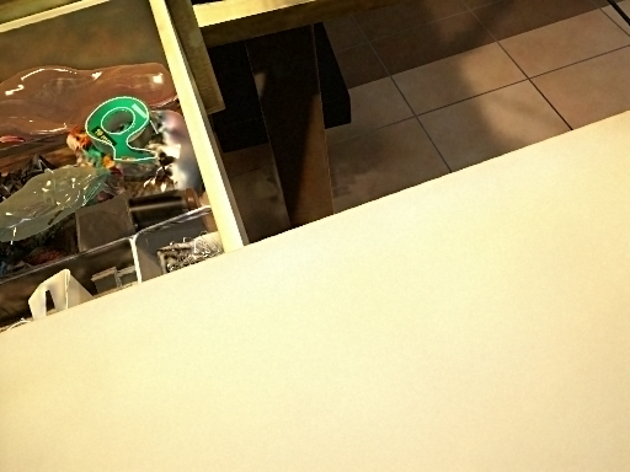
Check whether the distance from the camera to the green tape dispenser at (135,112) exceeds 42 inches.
No.
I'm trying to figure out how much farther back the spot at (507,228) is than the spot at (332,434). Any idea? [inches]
1.6 inches.
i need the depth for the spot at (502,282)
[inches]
9.1 inches.
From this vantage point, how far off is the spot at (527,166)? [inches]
10.3 inches.
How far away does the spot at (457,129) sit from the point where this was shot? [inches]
58.6 inches.
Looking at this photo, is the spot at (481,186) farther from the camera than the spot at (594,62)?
No.
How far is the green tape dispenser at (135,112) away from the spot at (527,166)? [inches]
14.4 inches.
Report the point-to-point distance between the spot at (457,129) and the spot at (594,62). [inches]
19.2 inches.
